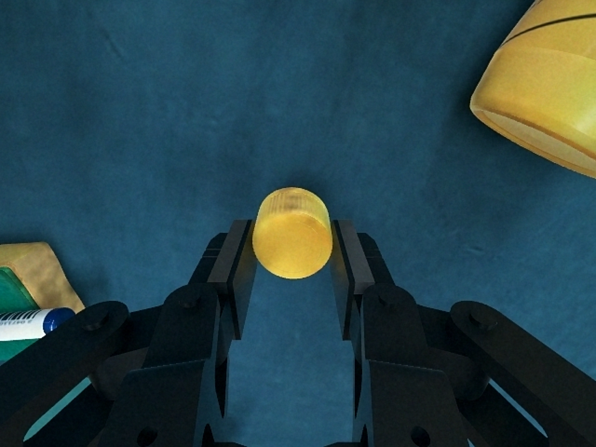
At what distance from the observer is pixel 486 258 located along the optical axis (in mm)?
155

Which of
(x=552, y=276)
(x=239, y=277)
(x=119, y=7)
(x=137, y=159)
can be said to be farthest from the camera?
(x=552, y=276)

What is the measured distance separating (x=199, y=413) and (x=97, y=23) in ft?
0.454

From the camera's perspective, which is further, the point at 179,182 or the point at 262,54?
the point at 179,182

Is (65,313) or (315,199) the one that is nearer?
(315,199)

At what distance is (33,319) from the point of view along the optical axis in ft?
0.459

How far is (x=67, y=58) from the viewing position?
4.47 inches

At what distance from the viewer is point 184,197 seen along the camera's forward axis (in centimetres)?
14.1

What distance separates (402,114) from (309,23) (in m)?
0.052

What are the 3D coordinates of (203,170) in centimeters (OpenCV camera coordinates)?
(-4.5, -2.5, 13.5)

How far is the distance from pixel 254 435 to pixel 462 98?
0.289 meters

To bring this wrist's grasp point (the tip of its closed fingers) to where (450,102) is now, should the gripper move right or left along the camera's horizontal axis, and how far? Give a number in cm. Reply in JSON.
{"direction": "right", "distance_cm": 6.6}

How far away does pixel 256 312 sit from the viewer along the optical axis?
6.98 inches

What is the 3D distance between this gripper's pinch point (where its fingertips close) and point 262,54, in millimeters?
78

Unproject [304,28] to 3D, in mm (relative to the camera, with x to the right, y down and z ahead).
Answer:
(2, -74, 108)

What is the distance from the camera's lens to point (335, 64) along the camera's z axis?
11.3 cm

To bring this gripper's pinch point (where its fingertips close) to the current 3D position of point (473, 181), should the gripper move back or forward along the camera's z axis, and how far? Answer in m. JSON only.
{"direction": "forward", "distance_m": 0.031}

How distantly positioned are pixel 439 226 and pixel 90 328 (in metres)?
0.147

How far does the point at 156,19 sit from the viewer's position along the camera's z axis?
0.107 metres

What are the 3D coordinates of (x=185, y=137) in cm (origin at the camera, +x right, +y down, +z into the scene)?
(-5.0, -3.9, 12.7)

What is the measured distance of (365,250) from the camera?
91 mm

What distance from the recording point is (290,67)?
114 mm

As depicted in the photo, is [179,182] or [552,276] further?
[552,276]

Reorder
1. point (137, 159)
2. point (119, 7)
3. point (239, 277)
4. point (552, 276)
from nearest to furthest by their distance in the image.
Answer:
point (239, 277)
point (119, 7)
point (137, 159)
point (552, 276)

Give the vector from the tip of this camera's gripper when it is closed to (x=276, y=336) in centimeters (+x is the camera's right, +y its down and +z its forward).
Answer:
(-1.3, 6.5, 8.3)

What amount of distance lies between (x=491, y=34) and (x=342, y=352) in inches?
7.34

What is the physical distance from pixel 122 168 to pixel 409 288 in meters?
0.165
